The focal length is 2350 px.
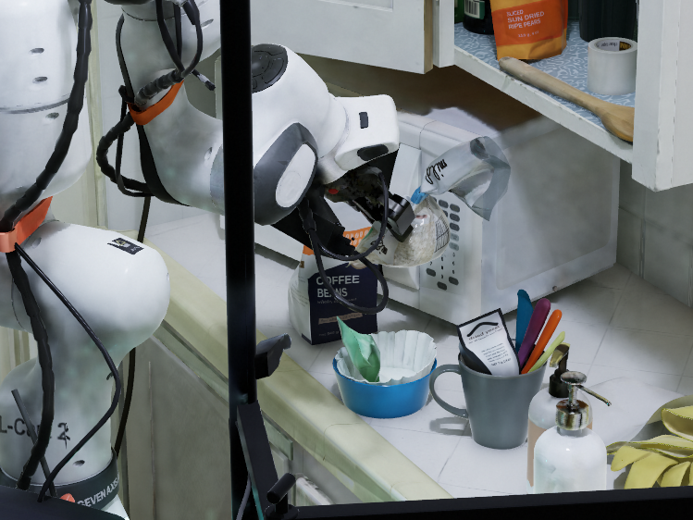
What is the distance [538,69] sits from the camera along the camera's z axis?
2650 mm

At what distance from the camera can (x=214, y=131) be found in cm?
243.2

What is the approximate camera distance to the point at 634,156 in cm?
243.5

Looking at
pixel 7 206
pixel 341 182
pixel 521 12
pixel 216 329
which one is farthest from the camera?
pixel 216 329

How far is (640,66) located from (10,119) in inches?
26.39

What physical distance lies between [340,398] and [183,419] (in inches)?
14.68

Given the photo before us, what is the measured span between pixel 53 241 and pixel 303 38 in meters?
0.721

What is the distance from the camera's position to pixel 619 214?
306.5cm

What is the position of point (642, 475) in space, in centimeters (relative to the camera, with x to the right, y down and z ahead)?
(31.4, 22.8, 250.4)

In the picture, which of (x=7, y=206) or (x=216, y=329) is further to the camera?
(x=216, y=329)

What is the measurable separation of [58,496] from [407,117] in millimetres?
790

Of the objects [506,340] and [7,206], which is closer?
[7,206]

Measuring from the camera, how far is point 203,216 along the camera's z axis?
3247 mm

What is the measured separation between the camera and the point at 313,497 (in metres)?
2.717

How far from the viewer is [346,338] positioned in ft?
8.792

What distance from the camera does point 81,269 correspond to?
215.2cm

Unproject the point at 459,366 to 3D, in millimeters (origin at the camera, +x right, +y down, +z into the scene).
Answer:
(125, 118, 2609)
